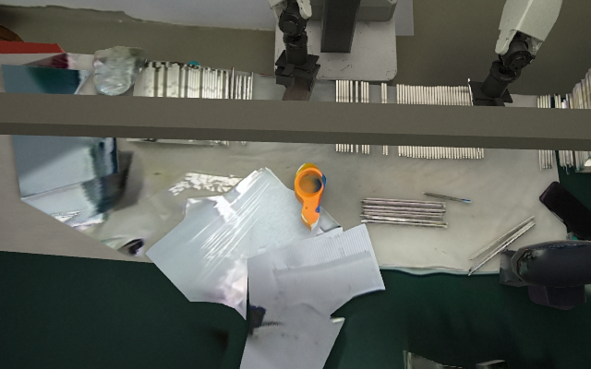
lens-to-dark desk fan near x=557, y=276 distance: 1.15 meters
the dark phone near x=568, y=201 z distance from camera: 1.40 meters
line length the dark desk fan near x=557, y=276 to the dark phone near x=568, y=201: 0.34 meters
